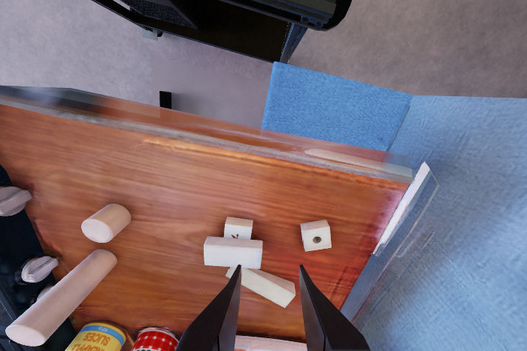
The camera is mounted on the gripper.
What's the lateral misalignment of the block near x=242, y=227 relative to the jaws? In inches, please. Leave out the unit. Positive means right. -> -1.2
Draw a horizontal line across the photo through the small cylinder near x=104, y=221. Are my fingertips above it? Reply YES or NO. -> NO
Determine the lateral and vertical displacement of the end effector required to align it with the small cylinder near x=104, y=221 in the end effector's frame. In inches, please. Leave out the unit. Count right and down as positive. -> (-6.4, -1.5)
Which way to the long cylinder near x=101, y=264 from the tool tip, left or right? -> left
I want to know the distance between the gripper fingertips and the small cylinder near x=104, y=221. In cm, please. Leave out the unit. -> 16.8
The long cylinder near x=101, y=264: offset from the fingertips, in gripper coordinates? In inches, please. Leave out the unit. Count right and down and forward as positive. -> (-7.7, 1.0, 1.9)
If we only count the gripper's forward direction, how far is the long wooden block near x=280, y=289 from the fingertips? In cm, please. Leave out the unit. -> 6.5
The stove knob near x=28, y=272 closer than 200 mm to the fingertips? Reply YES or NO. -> NO
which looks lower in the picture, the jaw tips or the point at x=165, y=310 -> the point at x=165, y=310
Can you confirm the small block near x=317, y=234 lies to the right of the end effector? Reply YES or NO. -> YES
